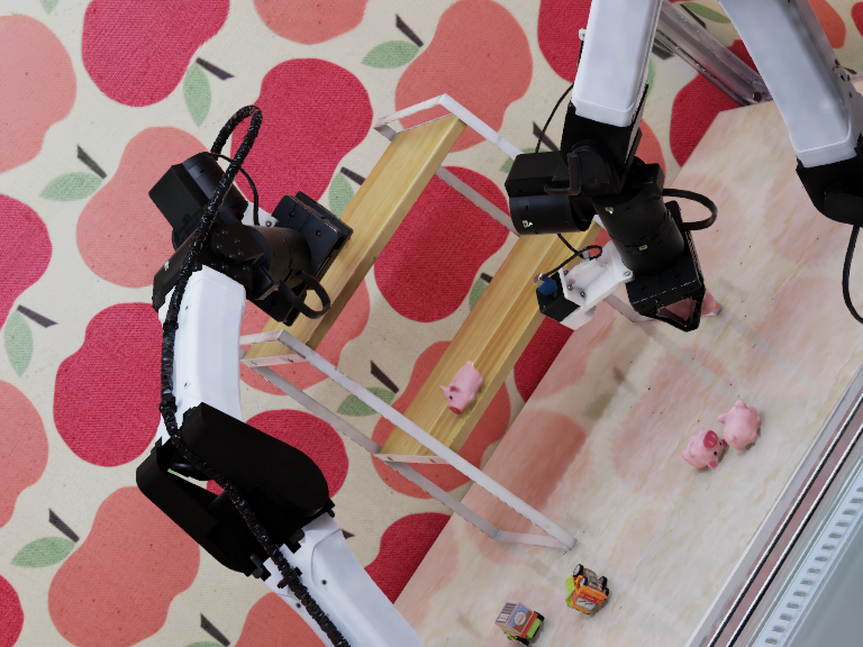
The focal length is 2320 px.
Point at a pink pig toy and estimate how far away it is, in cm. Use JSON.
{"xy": [468, 374], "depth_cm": 224.0}
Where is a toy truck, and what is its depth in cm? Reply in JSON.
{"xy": [514, 618], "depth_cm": 218.0}
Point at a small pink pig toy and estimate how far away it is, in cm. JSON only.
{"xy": [699, 445], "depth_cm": 208.9}
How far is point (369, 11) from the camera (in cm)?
263.1
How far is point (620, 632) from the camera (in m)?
2.045
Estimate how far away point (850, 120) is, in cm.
187.8
